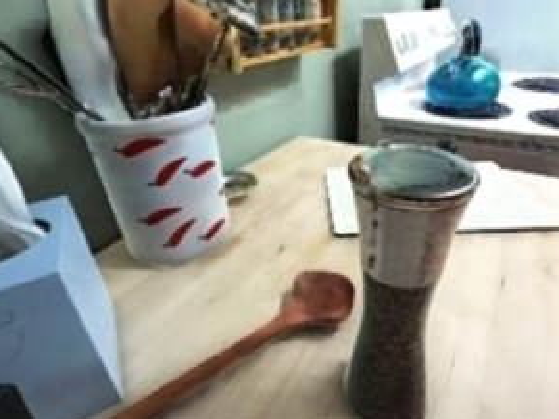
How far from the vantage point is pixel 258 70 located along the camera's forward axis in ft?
2.021

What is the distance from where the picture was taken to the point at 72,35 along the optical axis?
0.325m

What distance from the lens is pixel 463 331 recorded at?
0.298 m

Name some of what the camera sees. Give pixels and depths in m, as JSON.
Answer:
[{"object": "utensil crock", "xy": [179, 148], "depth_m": 0.345}, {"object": "wooden spoon", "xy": [312, 298], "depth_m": 0.334}, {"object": "wooden spatula", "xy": [150, 25], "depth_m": 0.351}, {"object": "pepper grinder", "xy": [377, 368], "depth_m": 0.221}]

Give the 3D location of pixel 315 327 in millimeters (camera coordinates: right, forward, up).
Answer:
(36, 318, -107)

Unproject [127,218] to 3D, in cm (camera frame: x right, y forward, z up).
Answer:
(-16.5, 38.2, -0.6)

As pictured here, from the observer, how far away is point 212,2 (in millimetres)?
311

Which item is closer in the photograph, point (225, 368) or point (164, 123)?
point (225, 368)

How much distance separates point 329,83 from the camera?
853mm

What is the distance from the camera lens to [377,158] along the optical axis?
0.175 m

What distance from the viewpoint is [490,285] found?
13.33 inches

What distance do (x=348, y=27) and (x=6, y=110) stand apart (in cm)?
80.4

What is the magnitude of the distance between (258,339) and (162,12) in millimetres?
342

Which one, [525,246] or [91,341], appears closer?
[91,341]

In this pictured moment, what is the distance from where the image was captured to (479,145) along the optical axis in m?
0.740

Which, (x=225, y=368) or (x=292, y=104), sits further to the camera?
(x=292, y=104)

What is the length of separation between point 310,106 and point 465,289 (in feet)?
1.929

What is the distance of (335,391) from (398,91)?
956 mm
